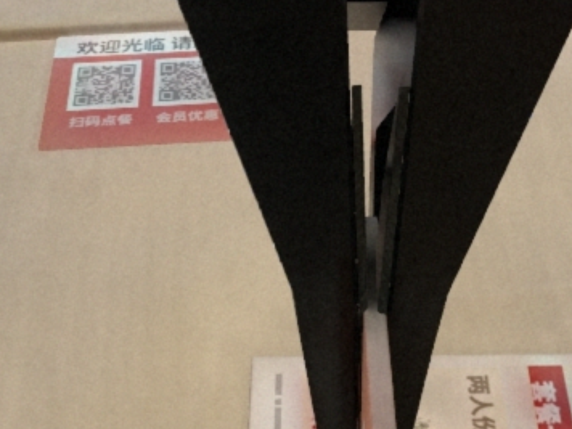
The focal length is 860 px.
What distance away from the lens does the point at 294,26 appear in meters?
0.099

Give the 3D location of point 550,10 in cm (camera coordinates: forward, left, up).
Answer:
(9.8, -2.9, 2.3)

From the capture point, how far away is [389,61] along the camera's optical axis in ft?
0.423

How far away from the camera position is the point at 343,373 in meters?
0.115

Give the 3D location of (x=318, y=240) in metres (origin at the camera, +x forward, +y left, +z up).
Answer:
(0.108, -0.004, -0.003)

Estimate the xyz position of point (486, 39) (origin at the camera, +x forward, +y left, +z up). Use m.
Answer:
(0.099, -0.023, 0.020)

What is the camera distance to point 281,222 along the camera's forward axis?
107 mm

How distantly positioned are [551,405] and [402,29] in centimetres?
37.8

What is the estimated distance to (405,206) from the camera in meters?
0.106

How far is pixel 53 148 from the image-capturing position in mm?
596

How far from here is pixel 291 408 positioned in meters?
0.453

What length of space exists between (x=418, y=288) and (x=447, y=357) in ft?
1.226

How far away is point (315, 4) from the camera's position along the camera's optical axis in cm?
9.8

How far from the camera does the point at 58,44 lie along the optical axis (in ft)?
2.200
